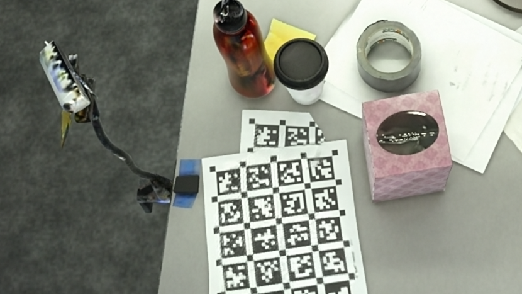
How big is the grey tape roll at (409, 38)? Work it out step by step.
Physical size ~ 11.2 cm
Edges: (388, 20), (388, 92)
Size in the image = 92 - 20 = 72 px
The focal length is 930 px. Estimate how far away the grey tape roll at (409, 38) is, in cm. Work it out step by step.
Distance from the camera = focal length * physical size / size in the image = 930 * 11.2 / 72 = 144.7 cm
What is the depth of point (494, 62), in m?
1.476
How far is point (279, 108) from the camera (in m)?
1.454
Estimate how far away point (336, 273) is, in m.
1.351
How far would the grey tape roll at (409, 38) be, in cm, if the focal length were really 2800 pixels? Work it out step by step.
Distance from the camera = focal length * physical size / size in the image = 2800 * 11.2 / 72 = 435.6 cm
